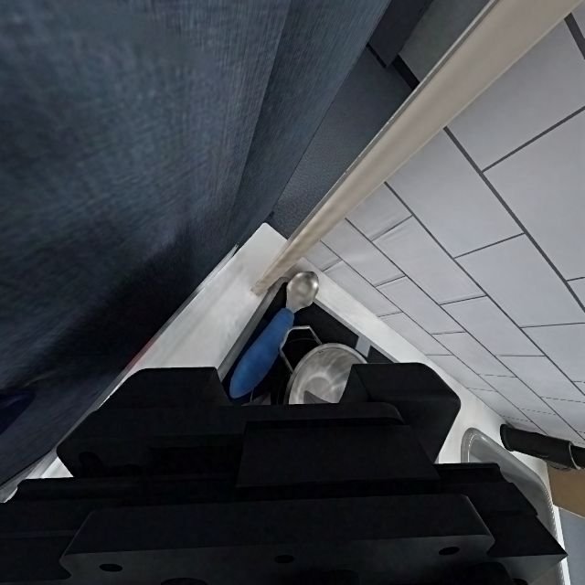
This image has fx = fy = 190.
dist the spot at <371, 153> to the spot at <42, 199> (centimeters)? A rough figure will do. 16 cm
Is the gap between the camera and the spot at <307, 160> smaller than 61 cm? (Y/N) N
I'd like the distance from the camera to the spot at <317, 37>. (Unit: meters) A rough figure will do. 0.24 m
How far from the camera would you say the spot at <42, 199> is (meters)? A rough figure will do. 0.10 m
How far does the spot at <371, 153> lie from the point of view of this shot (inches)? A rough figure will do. 2 in
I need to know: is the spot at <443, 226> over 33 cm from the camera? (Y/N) N
